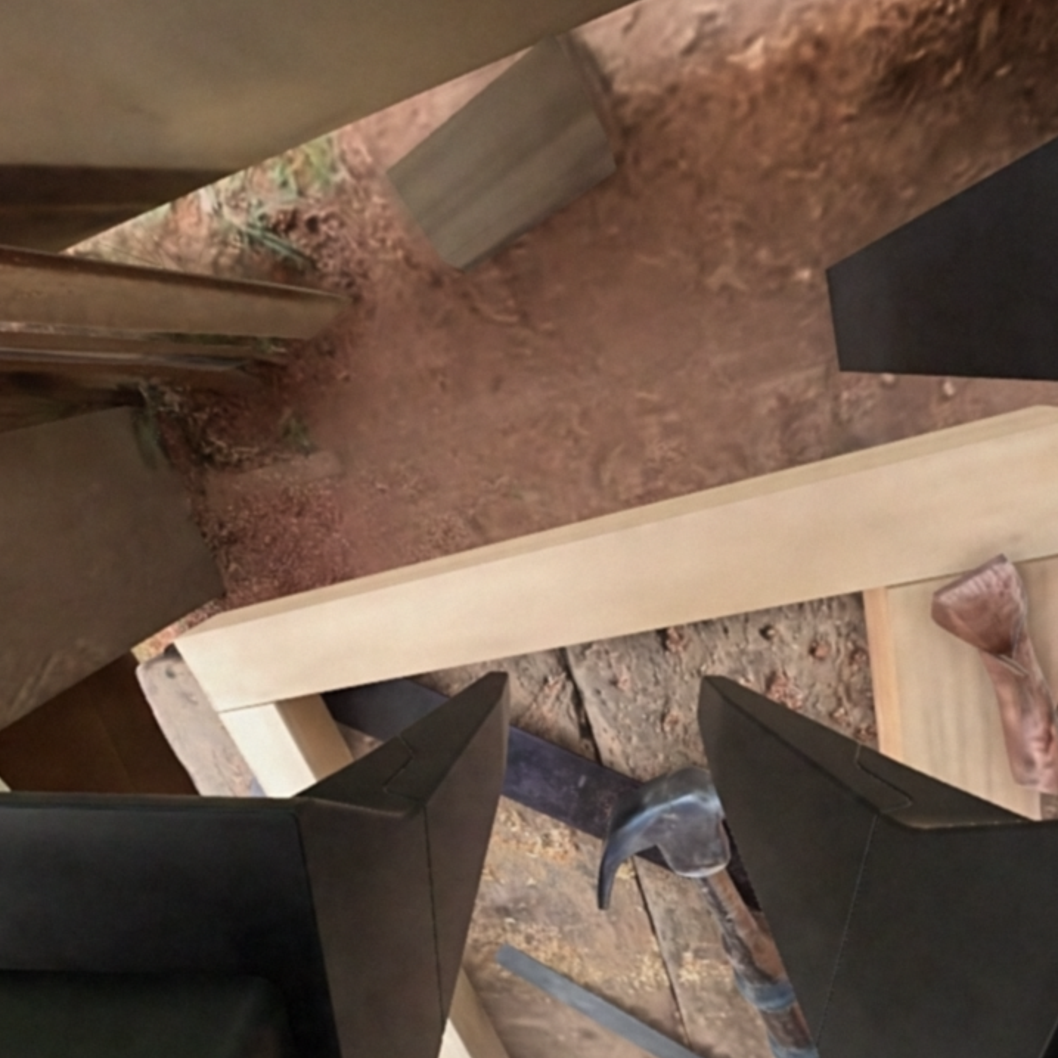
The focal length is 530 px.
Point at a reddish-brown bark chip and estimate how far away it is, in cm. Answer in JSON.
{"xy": [999, 624], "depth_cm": 18.1}
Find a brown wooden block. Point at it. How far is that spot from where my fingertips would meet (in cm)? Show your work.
Where the fingertips would meet: pixel (604, 700), depth ≈ 10.9 cm
Brown wooden block: pixel (514, 186), depth ≈ 68.0 cm
Forward = object depth - fingertip depth = 68.0 - 10.9 = 57.1 cm
Right of the fingertips ≈ -4.9 cm
Down from the fingertips ≈ -54.8 cm
Total distance = √(forward² + right² + down²) = √(57.1² + (-4.9)² + (-54.8)²) = 79.3 cm
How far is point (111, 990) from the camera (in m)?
0.038
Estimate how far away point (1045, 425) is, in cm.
16.7
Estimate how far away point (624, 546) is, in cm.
20.8
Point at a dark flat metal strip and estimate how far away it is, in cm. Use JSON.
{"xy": [551, 794], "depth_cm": 30.8}
